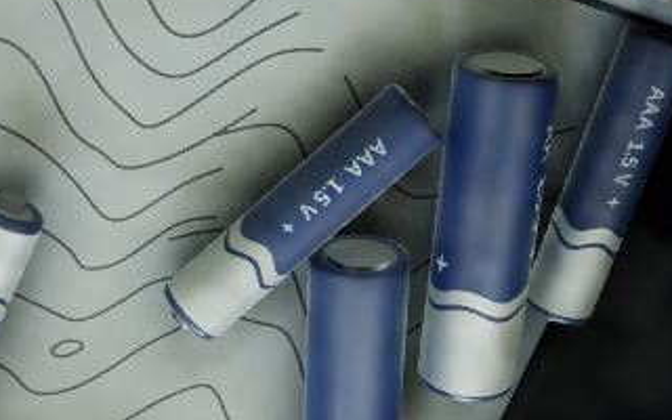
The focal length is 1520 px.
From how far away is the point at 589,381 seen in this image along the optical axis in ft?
0.733

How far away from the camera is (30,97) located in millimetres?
200

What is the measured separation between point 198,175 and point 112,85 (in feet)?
0.059

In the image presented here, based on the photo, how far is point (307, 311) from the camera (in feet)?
0.701

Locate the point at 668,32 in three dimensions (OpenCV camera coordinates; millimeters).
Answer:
(45, -24, 210)

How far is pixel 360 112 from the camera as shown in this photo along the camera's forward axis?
0.675 feet

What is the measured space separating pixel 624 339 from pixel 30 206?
0.085 m

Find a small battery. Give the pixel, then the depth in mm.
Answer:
(580, 278), 217 mm

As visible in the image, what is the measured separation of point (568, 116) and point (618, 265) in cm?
2.3

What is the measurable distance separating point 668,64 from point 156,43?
0.068 metres

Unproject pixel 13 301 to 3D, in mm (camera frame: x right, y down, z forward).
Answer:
(-45, 13, 211)

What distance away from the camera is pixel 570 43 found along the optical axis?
21.3cm

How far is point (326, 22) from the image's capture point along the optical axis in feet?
0.669

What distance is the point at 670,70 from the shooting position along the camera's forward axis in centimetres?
20.6

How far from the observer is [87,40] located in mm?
198
